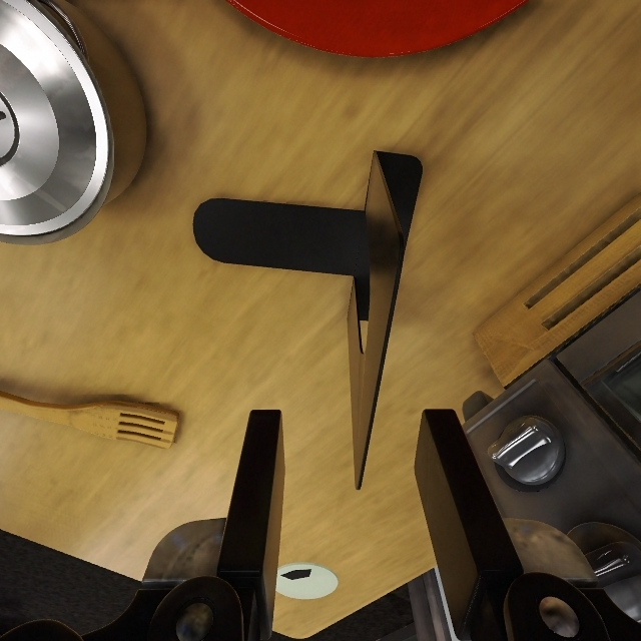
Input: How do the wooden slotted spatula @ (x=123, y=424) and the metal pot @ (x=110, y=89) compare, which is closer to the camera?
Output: the metal pot
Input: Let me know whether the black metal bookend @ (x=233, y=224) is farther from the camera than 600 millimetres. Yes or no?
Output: no
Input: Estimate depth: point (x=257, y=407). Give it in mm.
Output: around 356 millimetres
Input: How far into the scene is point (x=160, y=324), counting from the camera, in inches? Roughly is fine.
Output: around 12 inches
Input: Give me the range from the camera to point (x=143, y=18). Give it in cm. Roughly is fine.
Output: around 21 centimetres
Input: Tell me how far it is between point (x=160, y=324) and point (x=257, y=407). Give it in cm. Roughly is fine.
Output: around 11 centimetres
